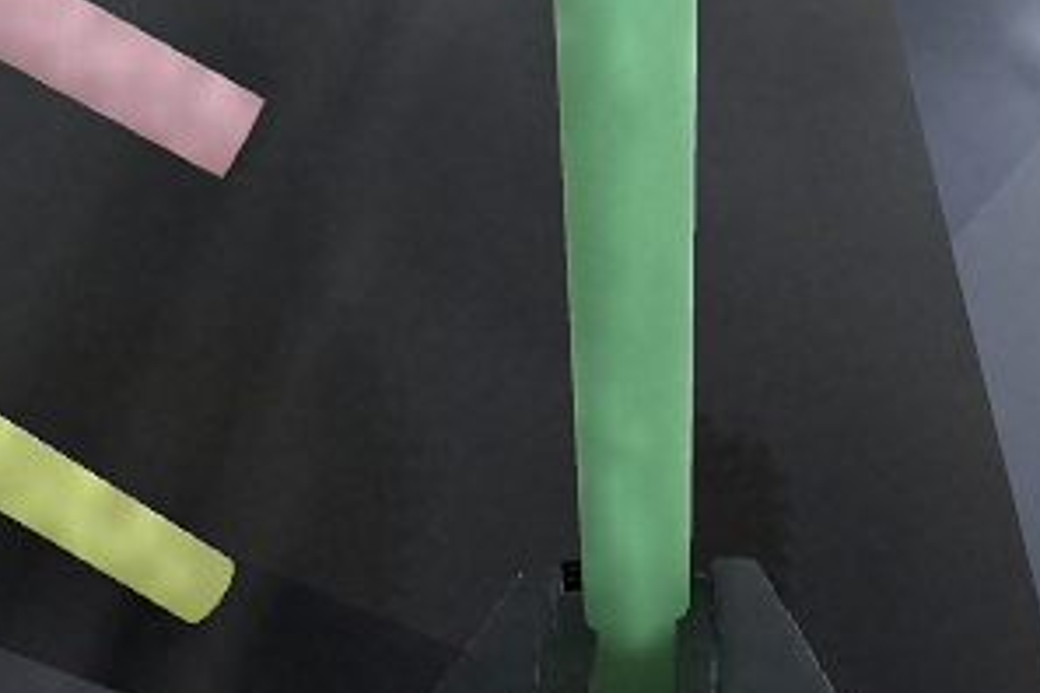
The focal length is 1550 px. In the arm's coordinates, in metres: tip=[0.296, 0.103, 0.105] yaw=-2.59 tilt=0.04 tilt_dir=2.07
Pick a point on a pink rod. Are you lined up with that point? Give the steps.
Pink rod: pixel (71, 50)
Spot straight below the gripper: (650, 391)
Gap right in the picture: about -0.036 m
Gap up in the picture: about 0.031 m
Picture right, in the arm's axes = (cos(yaw), sin(yaw)) = (cos(-2.59), sin(-2.59)) = (-0.852, -0.524)
Picture up, in the arm's axes = (-sin(yaw), cos(yaw)) = (0.524, -0.852)
Move = gap right * picture right + gap up * picture up = -0.036 * (-0.852, -0.524) + 0.031 * (0.524, -0.852) = (0.047, -0.008) m
Target = tip + move = (0.296, 0.103) + (0.047, -0.008) = (0.343, 0.095) m
Length of the move = sqrt(0.047^2 + (-0.008)^2) = 0.048 m
Lined up (within 0.02 m)? 0.048 >= 0.02, so no
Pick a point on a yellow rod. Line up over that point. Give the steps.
Yellow rod: pixel (29, 495)
Spot straight below the gripper: (650, 391)
Gap right in the picture: about -0.048 m
Gap up in the picture: about -0.005 m
Picture right, in the arm's axes = (cos(yaw), sin(yaw)) = (cos(-2.59), sin(-2.59)) = (-0.852, -0.524)
Picture up, in the arm's axes = (-sin(yaw), cos(yaw)) = (0.524, -0.852)
Move = gap right * picture right + gap up * picture up = -0.048 * (-0.852, -0.524) + (-0.005) * (0.524, -0.852) = (0.038, 0.029) m
Target = tip + move = (0.296, 0.103) + (0.038, 0.029) = (0.334, 0.132) m
Length of the move = sqrt(0.038^2 + 0.029^2) = 0.048 m
Lined up before moving (within 0.02 m)? 0.048 >= 0.02, so no
